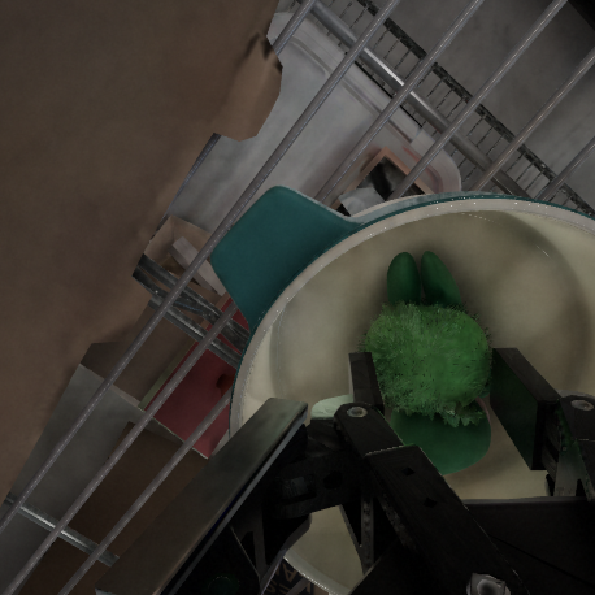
How much approach distance remains between the fingertips and the spot at pixel column 109, row 270? Reply in plain English.
Along where the gripper points, the separation between its tips and the spot at pixel column 109, row 270 is 1.3 cm.
Give the vertical distance between the gripper's pointing direction and the spot at pixel column 155, row 204 in the hand-mounted camera view. Reply in plain English.
Relative to where the jaws point in the wrist view, the spot at pixel column 155, row 204 is 5.6 cm up.
What's the along-axis gap between the gripper tips and the spot at pixel column 155, row 204? Reply in plain English.
The fingertips would draw even with the spot at pixel column 155, row 204 after a forward move of 1.4 cm.
